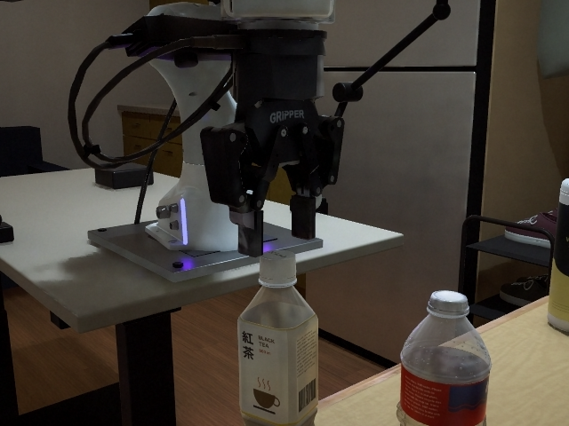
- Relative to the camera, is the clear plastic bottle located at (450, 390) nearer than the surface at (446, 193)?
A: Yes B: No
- A
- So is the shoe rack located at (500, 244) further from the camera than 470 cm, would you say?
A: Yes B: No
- B
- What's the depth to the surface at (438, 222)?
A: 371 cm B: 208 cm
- B
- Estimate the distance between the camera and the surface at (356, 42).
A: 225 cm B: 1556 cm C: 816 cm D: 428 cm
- A
